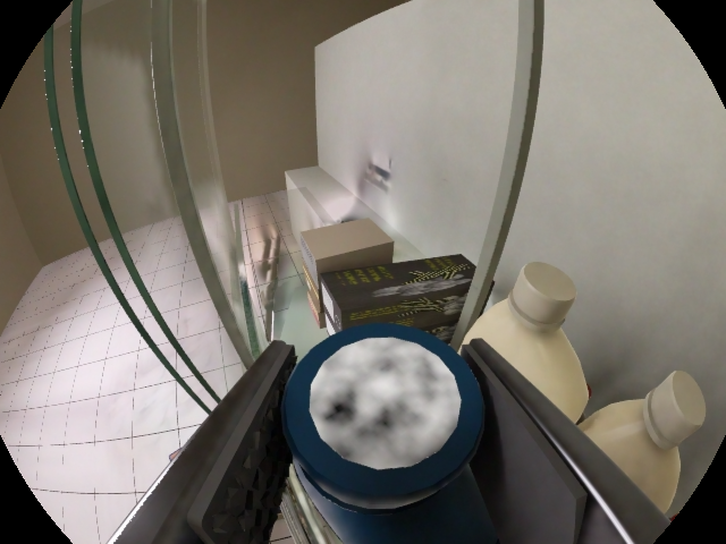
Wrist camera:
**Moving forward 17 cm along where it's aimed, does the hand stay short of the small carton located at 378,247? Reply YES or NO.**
YES.

